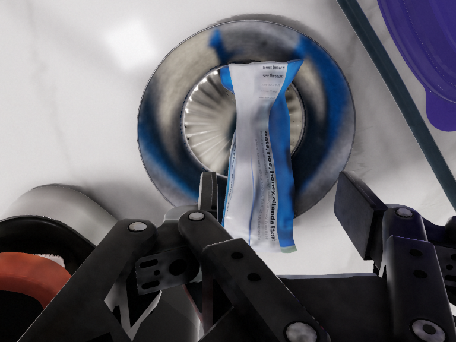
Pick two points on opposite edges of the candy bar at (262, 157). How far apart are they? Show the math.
Actual size ≈ 12.3 cm
Edges: (262, 61), (262, 252)
Size in pixels = 252 - 61 = 191 px
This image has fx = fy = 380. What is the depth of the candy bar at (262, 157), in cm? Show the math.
Depth = focal length × actual size / size in pixels = 380 × 12.3 / 191 = 24.5 cm
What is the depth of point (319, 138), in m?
0.252
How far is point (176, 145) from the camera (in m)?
0.253
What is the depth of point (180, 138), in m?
0.256
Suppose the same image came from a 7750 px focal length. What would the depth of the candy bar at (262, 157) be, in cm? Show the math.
Depth = focal length × actual size / size in pixels = 7750 × 12.3 / 191 = 499.1 cm
